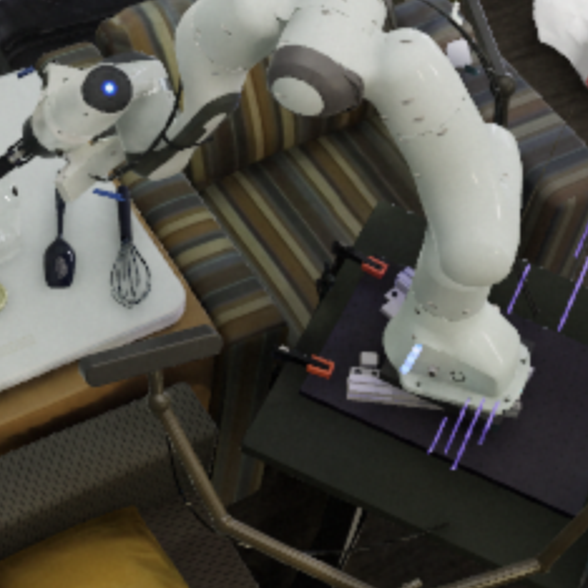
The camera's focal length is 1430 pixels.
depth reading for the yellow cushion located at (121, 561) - 2.1 m.
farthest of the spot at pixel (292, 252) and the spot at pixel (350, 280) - The spot at pixel (292, 252).
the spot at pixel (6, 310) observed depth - 2.3 m.
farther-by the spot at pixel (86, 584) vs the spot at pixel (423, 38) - 0.4 m.
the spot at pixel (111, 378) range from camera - 1.7 m.
